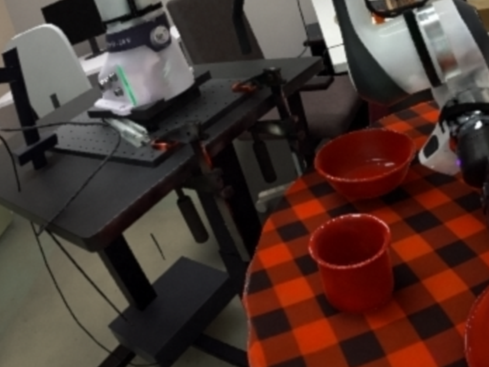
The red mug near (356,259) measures 0.080m across.
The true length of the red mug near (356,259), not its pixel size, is 0.115m.
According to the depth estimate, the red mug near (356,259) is 0.547m from the camera.
